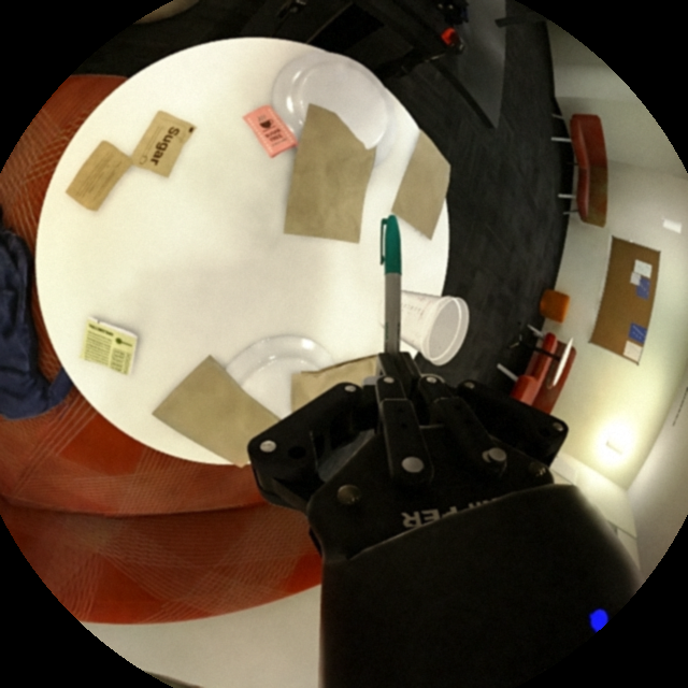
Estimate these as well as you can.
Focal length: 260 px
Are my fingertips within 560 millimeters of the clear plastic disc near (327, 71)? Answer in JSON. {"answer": true}
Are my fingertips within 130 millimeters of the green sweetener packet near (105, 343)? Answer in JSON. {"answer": false}
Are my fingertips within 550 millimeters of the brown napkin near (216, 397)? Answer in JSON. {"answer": true}
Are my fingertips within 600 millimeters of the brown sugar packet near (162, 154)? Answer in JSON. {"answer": true}
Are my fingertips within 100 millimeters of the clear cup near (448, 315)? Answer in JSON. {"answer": false}
